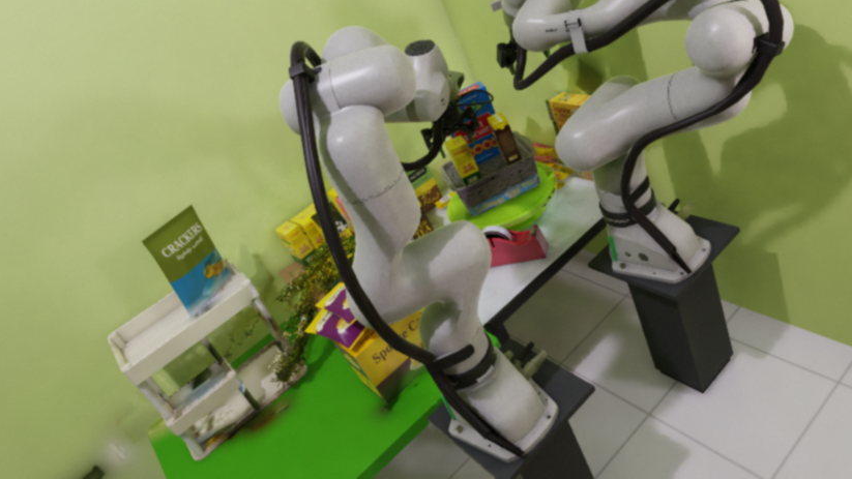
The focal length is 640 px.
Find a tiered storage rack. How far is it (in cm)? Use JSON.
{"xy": [213, 416], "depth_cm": 157.9}
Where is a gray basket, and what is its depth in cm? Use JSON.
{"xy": [512, 187], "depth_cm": 170.0}
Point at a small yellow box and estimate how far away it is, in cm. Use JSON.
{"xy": [459, 156], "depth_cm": 163.8}
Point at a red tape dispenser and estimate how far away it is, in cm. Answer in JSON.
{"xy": [528, 248], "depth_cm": 156.9}
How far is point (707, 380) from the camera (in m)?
1.530
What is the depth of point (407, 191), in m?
0.990
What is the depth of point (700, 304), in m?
1.447
